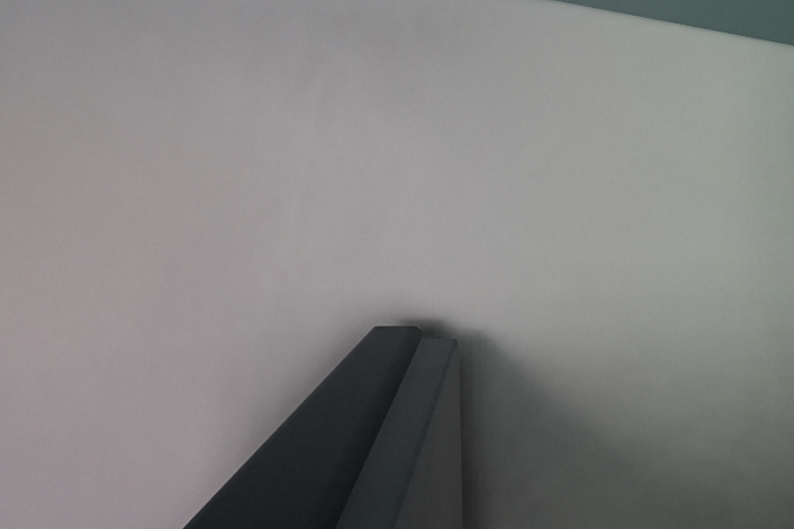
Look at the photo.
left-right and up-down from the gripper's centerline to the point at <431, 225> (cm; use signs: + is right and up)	-2, 2
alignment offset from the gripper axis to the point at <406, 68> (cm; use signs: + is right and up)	-2, 3
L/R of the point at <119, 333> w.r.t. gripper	left
